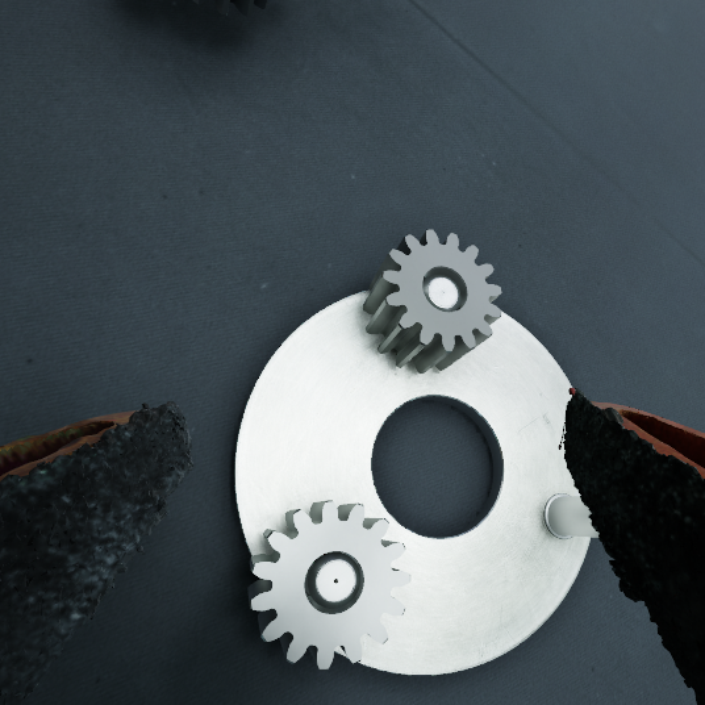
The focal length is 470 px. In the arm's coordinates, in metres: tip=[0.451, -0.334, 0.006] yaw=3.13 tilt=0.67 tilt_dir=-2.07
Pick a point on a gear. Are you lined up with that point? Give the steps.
Gear: at (411, 261)
Going straight down, the gripper lands at: (310, 485)
Offset right in the picture ≈ 0.025 m
Offset up in the picture ≈ 0.069 m
Picture right, in the arm's axes = (cos(yaw), sin(yaw)) = (cos(3.13), sin(3.13)) = (-1.000, 0.012)
Picture up, in the arm's axes = (-sin(yaw), cos(yaw)) = (-0.012, -1.000)
Move = offset right × picture right + offset up × picture up = 0.025 × (-1.000, 0.012) + 0.069 × (-0.012, -1.000) = (-0.026, -0.069) m
Target = tip + move = (0.451, -0.334) + (-0.026, -0.069) = (0.425, -0.403) m
Distance to move = √((-0.026)² + (-0.069)²) = 0.074 m
Lined up (within 0.02 m)? 0.074 ≥ 0.02, so no
